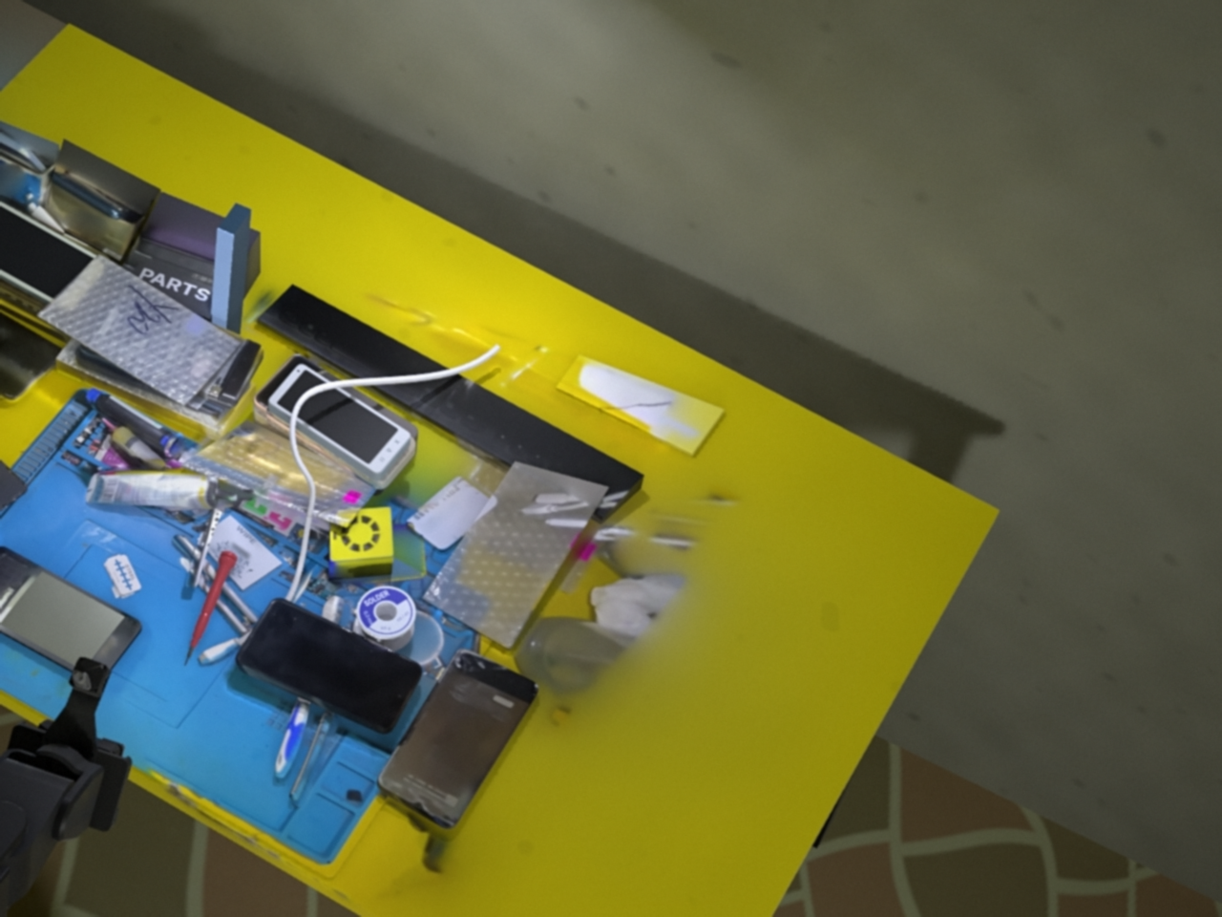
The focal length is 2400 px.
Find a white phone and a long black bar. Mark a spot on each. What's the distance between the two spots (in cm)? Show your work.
White phone: pixel (320, 419), depth ≈ 229.5 cm
Long black bar: pixel (501, 436), depth ≈ 237.1 cm
Difference in the image plane ≈ 17.1 cm
Depth difference = 237.1 − 229.5 = 7.6 cm
Straight-line distance = √(difference in the image plane² + depth difference²) = √(17.1² + 7.6²) = 18.7 cm
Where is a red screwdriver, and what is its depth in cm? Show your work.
Position in the image: (227, 564)
Edges: (185, 665), (230, 551)
Size in the image = √((230 − 185)² + (665 − 551)²) = 123 px
Physical size ≈ 11.8 cm
Depth = focal length × physical size / size in the image = 2400 × 11.8 / 123 = 230.2 cm
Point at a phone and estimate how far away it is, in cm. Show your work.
Position in the image: (437, 759)
Edges: (418, 712), (496, 760)
Size in the image = √((496 − 418)² + (760 − 712)²) = 92 px
Physical size ≈ 8.5 cm
Depth = focal length × physical size / size in the image = 2400 × 8.5 / 92 = 221.7 cm
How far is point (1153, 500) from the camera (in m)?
2.498
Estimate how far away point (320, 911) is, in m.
2.878
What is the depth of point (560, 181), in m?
2.547
